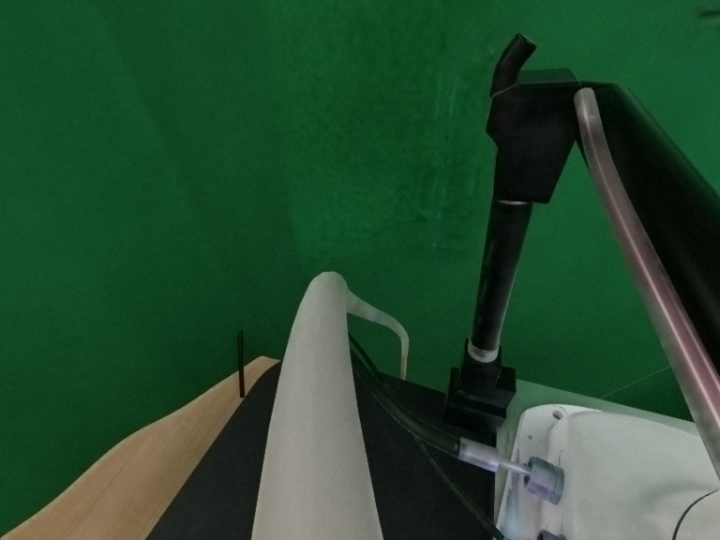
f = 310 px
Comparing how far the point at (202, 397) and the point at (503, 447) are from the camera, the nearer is the point at (503, 447).
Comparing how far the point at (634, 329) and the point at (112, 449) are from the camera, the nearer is the point at (634, 329).
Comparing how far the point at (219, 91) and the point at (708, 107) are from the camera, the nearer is the point at (708, 107).
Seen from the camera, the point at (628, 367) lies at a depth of 680 mm.
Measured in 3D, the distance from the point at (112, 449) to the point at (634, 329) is 1502 mm.
